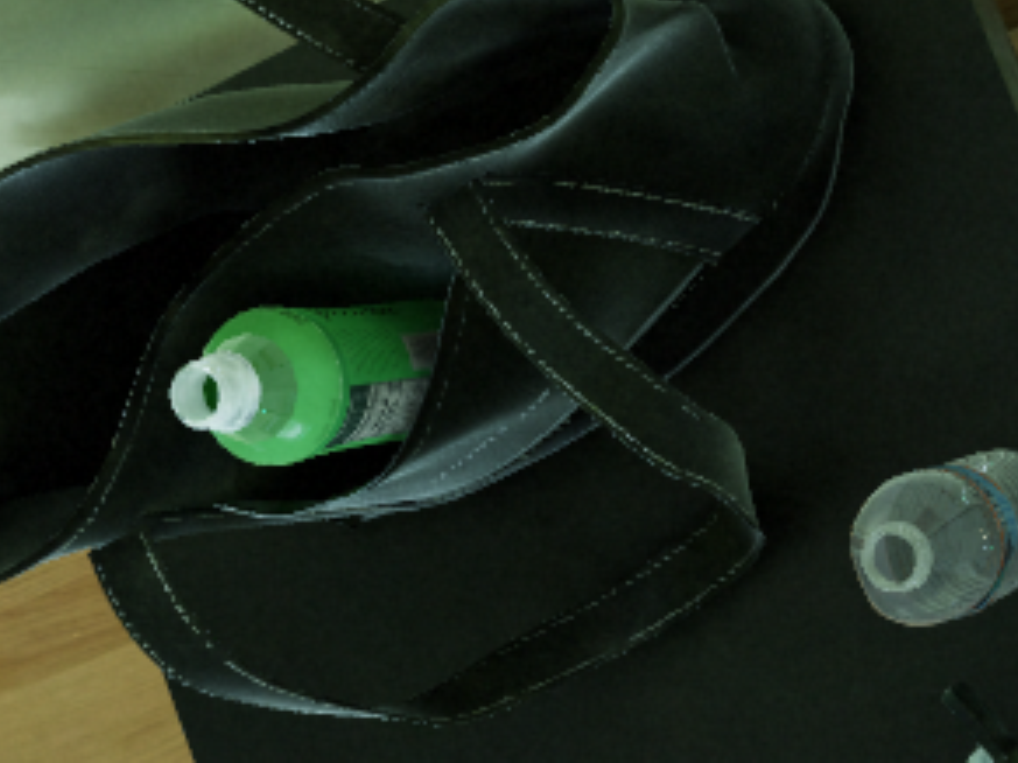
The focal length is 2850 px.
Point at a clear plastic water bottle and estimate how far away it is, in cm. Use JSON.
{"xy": [967, 533], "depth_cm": 119.4}
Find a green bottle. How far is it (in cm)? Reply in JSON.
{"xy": [264, 397], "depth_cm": 113.9}
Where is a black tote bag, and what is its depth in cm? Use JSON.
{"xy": [19, 306], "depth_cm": 134.1}
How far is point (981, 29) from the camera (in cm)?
135.7
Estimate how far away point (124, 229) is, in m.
1.351
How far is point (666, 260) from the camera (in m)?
1.349
